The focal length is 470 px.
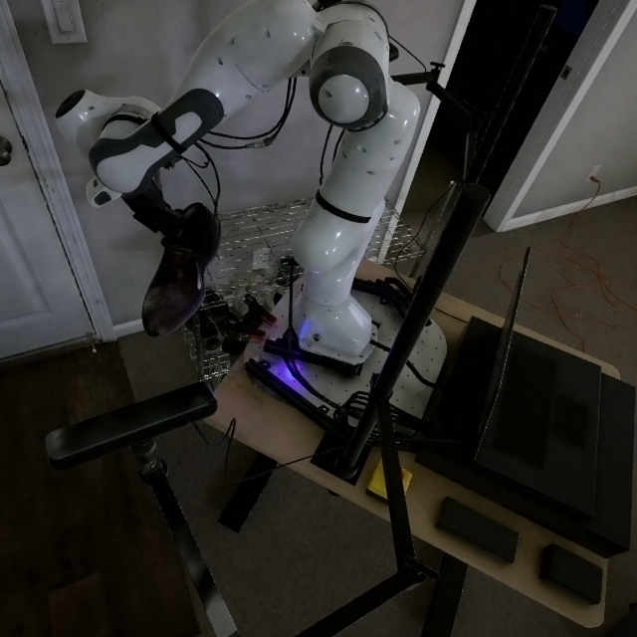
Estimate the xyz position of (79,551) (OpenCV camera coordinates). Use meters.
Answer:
(-0.780, 0.761, 1.527)

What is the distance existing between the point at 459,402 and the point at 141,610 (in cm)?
118.9

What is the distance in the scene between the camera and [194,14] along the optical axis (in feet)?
4.067

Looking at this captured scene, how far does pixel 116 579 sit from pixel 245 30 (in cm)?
159.3

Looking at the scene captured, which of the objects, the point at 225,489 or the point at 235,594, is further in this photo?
the point at 225,489

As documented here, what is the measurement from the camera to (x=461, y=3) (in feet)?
5.154

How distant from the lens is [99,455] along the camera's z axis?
48.4cm

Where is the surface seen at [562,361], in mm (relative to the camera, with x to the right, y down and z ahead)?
(608, 108, 1166)

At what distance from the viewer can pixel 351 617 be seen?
52.9cm

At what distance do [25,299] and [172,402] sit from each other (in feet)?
4.849

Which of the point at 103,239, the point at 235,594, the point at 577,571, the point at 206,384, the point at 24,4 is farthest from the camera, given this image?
the point at 103,239

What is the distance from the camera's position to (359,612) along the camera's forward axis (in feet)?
1.751

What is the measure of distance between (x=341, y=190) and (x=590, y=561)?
0.911 m

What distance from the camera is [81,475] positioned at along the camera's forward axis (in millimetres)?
1673

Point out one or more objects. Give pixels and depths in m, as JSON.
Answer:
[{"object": "dark sneaker", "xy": [184, 298], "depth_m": 1.021}, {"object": "light switch", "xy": [71, 37], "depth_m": 1.147}, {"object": "power brick", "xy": [502, 536], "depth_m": 0.947}, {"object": "black rail", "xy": [340, 433], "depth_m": 1.044}, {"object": "small black box", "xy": [566, 577], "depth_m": 0.905}, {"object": "laptop", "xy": [553, 461], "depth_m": 0.994}]

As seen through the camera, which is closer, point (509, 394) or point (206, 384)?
point (206, 384)

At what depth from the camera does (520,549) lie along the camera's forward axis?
0.969m

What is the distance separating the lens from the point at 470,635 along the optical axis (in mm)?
1535
